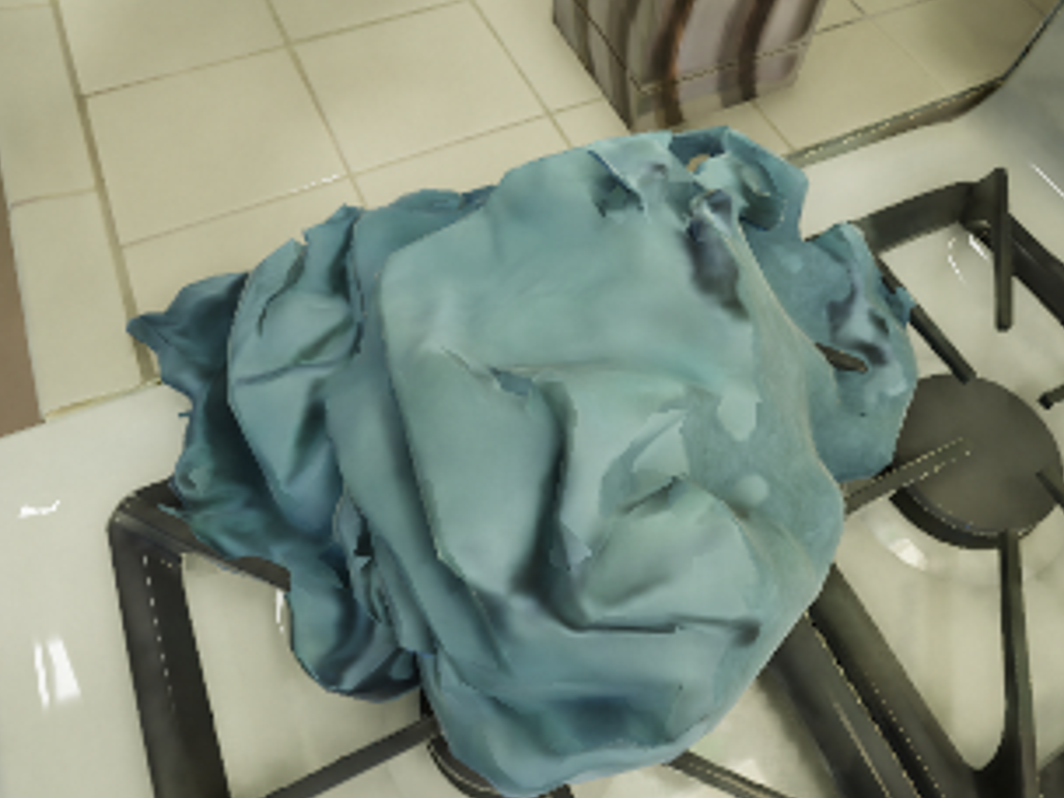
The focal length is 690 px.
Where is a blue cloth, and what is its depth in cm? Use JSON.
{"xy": [523, 404], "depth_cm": 19.3}
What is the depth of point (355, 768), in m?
0.21
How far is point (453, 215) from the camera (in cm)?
28.2
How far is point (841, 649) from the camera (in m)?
0.26
